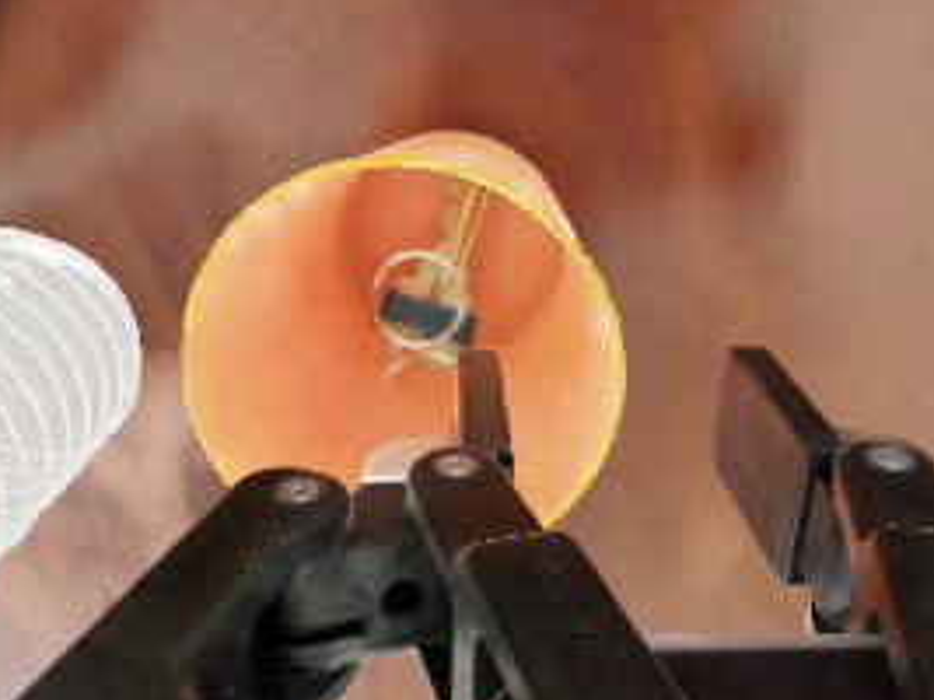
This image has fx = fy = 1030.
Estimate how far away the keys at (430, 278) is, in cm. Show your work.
Physical size ≈ 2.1 cm
Endpoints: (374, 274), (464, 281)
Apparent size = √((464 − 374)² + (281 − 274)²) = 90 px
Depth = focal length × physical size / apparent size = 1030 × 2.1 / 90 = 24.0 cm
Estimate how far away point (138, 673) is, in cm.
8.8
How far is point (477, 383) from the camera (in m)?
0.149
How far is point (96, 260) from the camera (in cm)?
26.5
